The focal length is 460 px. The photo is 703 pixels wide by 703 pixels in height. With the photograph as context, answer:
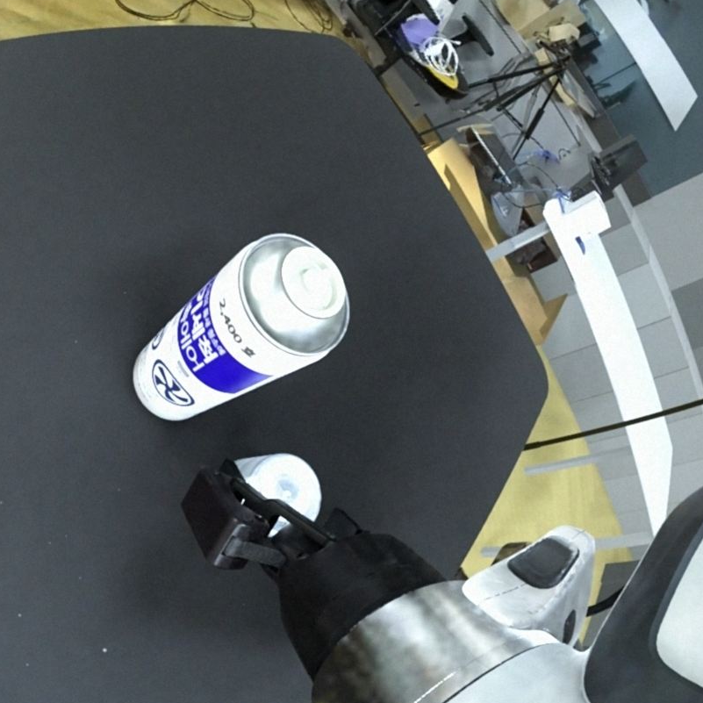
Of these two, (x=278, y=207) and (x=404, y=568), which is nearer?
(x=404, y=568)

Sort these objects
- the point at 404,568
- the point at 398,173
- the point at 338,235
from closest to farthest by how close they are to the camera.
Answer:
the point at 404,568 < the point at 338,235 < the point at 398,173

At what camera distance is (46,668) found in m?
0.194

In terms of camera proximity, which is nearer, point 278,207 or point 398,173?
point 278,207

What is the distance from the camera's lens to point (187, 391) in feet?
0.804

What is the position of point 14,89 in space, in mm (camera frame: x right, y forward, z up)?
(-288, 268, 214)

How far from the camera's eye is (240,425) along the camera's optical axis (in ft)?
1.125

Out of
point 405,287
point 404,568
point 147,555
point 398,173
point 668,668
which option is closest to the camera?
point 668,668

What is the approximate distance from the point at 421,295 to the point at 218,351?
38.0cm

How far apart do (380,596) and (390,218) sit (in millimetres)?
472

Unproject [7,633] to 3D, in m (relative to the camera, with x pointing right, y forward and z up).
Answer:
(-0.208, 0.187, -0.175)

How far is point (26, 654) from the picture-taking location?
0.189 metres

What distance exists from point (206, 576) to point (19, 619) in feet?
0.445

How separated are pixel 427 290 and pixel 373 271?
0.302ft

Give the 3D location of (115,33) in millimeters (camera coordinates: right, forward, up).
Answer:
(-247, 347, 321)

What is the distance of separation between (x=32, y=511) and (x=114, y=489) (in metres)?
0.058

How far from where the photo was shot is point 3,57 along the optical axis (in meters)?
0.262

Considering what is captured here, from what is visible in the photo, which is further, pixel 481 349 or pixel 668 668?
pixel 481 349

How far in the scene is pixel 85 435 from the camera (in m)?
0.263

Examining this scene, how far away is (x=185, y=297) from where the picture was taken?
0.342 metres

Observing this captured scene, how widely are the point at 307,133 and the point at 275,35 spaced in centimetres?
18.2

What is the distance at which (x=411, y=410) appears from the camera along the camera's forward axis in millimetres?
474

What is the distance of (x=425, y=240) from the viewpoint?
1.929ft
